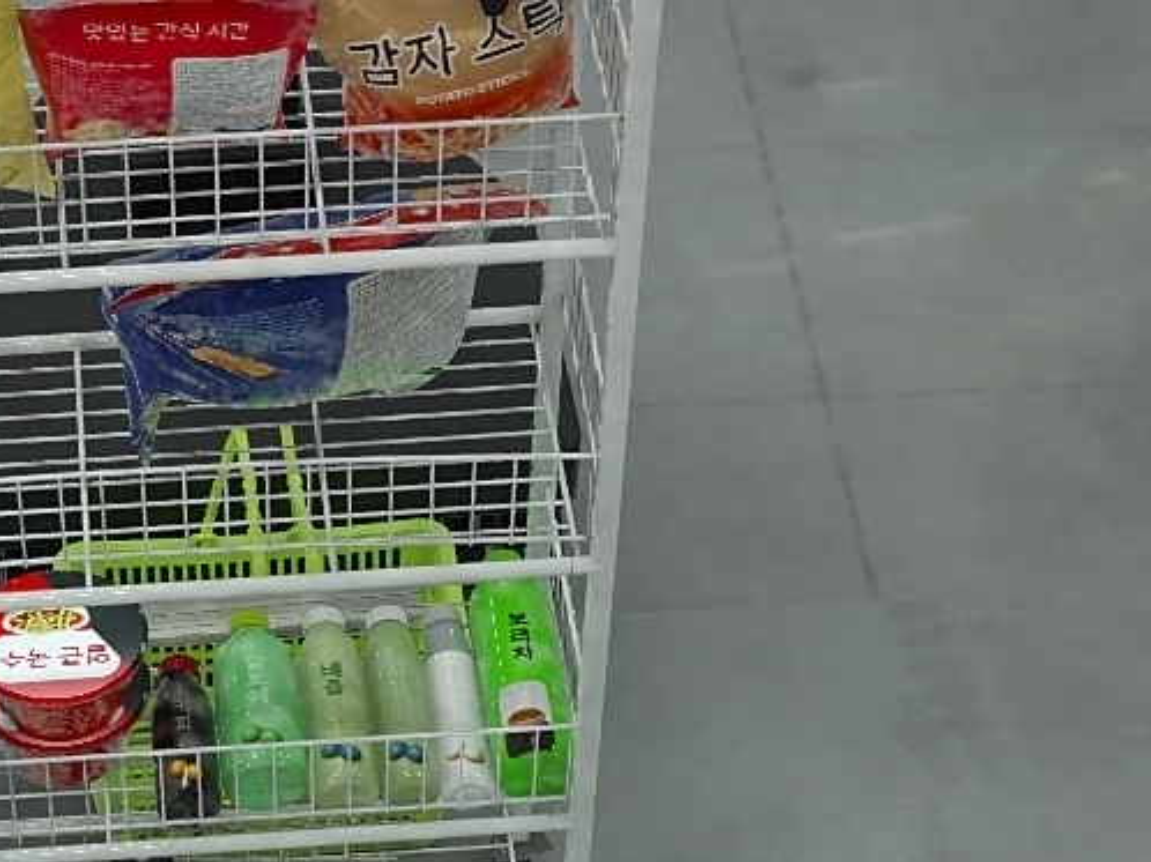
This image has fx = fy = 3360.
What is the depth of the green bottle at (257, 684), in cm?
246.1
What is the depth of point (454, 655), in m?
2.489
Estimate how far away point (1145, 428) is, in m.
3.260
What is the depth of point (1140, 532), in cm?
316.2
